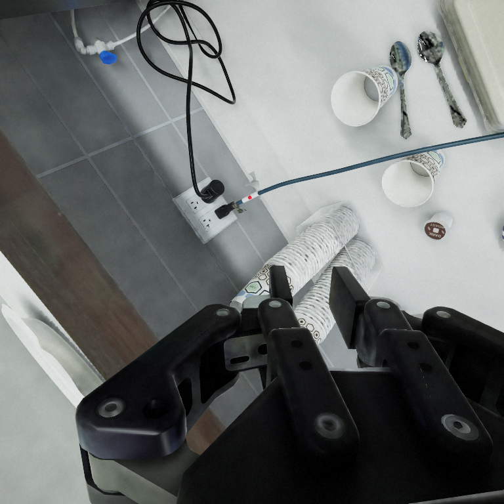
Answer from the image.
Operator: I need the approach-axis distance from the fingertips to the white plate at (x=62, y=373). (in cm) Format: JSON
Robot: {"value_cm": 8}
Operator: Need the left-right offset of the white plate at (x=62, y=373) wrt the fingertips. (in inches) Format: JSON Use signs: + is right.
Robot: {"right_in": -7}
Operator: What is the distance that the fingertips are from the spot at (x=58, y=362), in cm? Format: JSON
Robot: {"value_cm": 22}
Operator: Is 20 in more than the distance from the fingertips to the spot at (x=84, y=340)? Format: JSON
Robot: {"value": true}
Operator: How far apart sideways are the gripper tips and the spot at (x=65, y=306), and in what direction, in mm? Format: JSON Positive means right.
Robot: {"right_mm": -181}
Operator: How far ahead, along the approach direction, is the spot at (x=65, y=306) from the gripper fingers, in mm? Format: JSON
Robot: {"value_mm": 112}
